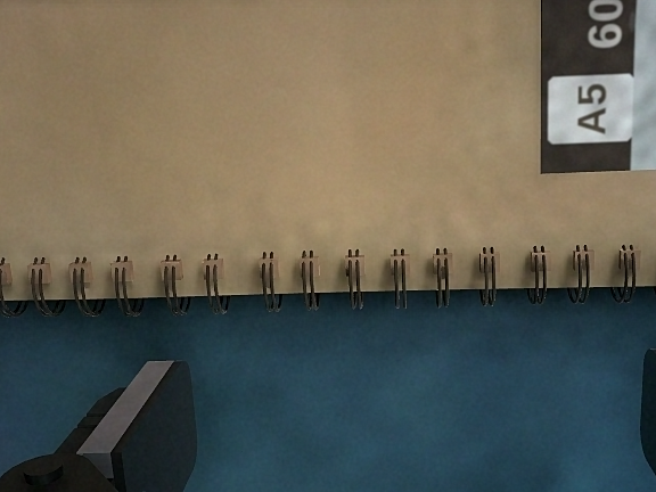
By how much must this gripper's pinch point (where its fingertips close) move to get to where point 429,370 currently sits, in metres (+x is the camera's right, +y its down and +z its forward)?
(0.004, -0.002, 0.009)

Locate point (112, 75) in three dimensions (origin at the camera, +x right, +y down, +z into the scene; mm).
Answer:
(-39, -31, 143)

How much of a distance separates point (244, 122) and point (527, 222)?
2.19 inches

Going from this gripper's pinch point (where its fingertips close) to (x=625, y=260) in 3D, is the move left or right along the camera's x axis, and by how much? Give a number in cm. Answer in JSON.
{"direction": "right", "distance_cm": 3.8}

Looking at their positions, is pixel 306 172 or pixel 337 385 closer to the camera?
pixel 306 172

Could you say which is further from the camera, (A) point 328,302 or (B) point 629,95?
(A) point 328,302

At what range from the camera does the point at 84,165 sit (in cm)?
14.8

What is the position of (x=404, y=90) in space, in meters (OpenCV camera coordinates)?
(0.014, -0.028, 0.140)

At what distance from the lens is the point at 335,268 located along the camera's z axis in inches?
5.85

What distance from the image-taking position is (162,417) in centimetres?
13.2

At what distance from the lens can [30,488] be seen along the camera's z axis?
0.339 feet

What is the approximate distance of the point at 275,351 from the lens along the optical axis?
0.164 metres

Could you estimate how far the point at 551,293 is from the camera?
157mm

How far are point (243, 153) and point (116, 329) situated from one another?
0.050m

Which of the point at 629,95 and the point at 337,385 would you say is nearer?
the point at 629,95

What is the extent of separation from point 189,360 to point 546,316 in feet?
0.246

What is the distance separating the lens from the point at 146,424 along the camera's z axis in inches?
4.88

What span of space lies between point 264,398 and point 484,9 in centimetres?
9.0

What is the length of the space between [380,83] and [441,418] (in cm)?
7.2

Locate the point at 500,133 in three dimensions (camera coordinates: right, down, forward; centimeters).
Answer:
(3.1, -2.0, 14.0)

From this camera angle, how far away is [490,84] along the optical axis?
13.8 cm

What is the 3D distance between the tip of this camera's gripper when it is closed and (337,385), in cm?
1.9

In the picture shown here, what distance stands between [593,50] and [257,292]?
7.6 cm

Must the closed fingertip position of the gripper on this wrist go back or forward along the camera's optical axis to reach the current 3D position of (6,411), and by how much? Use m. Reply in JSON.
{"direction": "forward", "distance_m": 0.019}

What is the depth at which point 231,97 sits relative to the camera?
0.142 m
